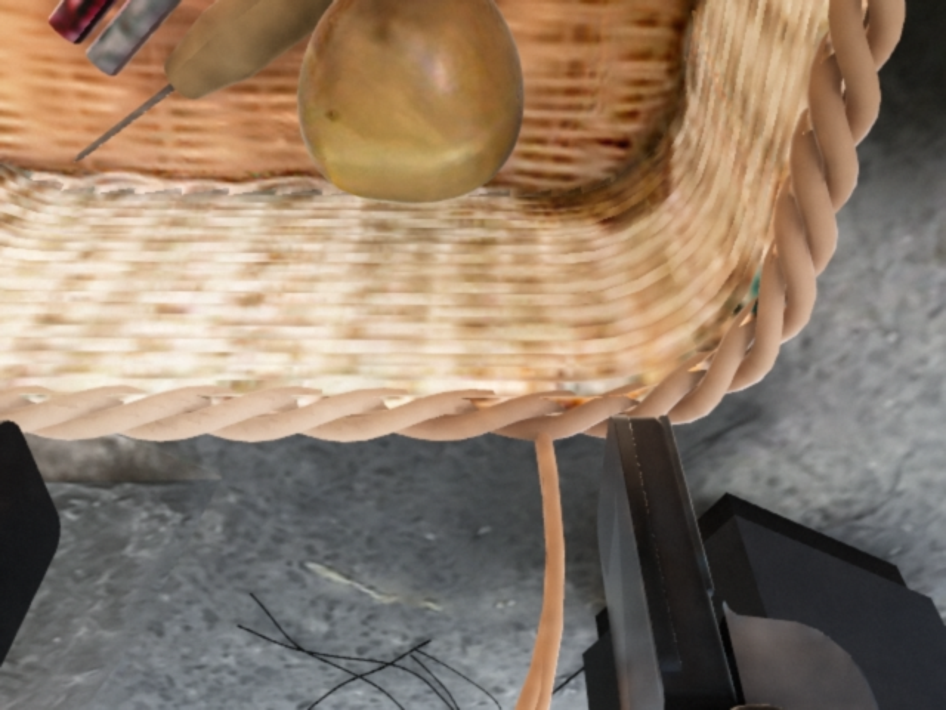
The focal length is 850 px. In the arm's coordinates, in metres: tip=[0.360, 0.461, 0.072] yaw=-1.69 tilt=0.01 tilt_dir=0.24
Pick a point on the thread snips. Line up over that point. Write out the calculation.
Thread snips: at (104, 51)
Where the gripper would land: (395, 103)
Error right in the picture ≈ -0.084 m
Error up in the picture ≈ 0.001 m
Picture right, in the arm's axes = (cos(yaw), sin(yaw)) = (cos(-1.69), sin(-1.69)) = (-0.119, -0.993)
Picture up, in the arm's axes = (-sin(yaw), cos(yaw)) = (0.993, -0.119)
Move = error right * picture right + error up * picture up = -0.084 * (-0.119, -0.993) + 0.001 * (0.993, -0.119) = (0.011, 0.083) m
New position = tip + move = (0.360, 0.461) + (0.011, 0.083) = (0.371, 0.544) m
Distance to move = sqrt(0.011^2 + 0.083^2) = 0.084 m
Lined up already (within 0.02 m)? 0.084 >= 0.02, so no
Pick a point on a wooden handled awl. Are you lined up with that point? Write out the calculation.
Wooden handled awl: at (243, 43)
Where the gripper would land: (395, 103)
Error right in the picture ≈ -0.043 m
Error up in the picture ≈ 0.005 m
Picture right, in the arm's axes = (cos(yaw), sin(yaw)) = (cos(-1.69), sin(-1.69)) = (-0.119, -0.993)
Picture up, in the arm's axes = (-sin(yaw), cos(yaw)) = (0.993, -0.119)
Move = error right * picture right + error up * picture up = -0.043 * (-0.119, -0.993) + 0.005 * (0.993, -0.119) = (0.010, 0.042) m
New position = tip + move = (0.360, 0.461) + (0.010, 0.042) = (0.370, 0.503) m
Distance to move = sqrt(0.010^2 + 0.042^2) = 0.043 m
Lined up (within 0.02 m)? 0.043 >= 0.02, so no
